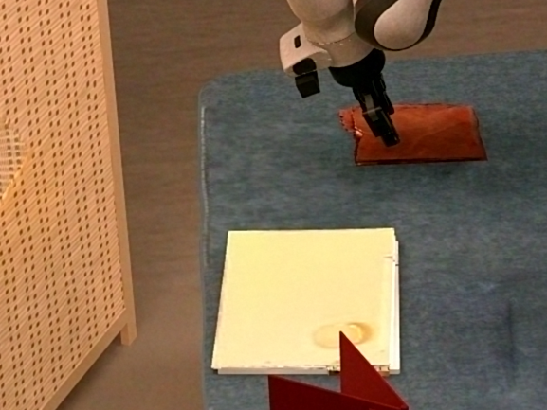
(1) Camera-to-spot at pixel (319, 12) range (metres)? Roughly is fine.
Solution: approximately 3.3 m
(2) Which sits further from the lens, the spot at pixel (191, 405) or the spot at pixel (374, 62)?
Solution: the spot at pixel (191, 405)
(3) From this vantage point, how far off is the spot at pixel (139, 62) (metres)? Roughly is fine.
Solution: approximately 5.4 m
